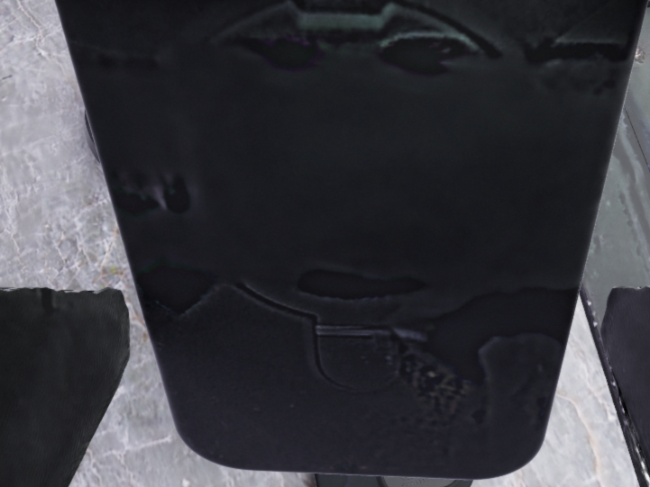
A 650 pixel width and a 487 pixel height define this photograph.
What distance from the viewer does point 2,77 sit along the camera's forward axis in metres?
0.415

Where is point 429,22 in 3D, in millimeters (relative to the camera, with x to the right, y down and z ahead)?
(13, -28, 80)

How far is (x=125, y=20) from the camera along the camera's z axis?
8.5cm

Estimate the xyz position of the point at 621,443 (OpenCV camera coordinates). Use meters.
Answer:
(0.151, 0.101, 0.325)

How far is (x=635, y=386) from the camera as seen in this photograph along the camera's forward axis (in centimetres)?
9.7

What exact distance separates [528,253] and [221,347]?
0.057 meters

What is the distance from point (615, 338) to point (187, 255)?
0.071m

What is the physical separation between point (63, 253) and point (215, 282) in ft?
0.955

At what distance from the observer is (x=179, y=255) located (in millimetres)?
108

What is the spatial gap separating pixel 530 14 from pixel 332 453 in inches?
3.77

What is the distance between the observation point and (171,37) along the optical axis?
85mm

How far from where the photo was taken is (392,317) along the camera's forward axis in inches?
4.39

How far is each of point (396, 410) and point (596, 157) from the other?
0.063 metres

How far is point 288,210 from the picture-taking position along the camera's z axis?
0.100 metres

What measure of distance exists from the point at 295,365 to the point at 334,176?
42 mm

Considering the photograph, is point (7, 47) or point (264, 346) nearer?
point (264, 346)

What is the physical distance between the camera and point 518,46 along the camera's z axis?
80mm

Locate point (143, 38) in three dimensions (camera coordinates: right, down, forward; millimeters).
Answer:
(-23, -27, 86)

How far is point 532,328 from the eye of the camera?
0.109 metres
